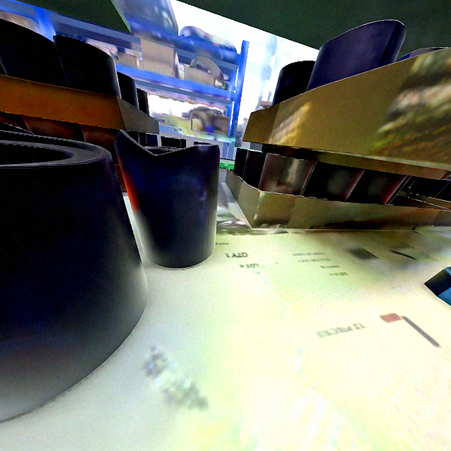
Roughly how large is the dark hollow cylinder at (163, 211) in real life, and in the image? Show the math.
Real span ~ 13.4 cm
Endpoints: (160, 266), (167, 146)
Apparent span = sqrt((167 - 160)**2 + (266 - 146)**2) = 120 px
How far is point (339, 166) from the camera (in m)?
0.250
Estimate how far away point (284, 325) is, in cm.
11.8
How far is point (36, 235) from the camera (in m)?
0.044
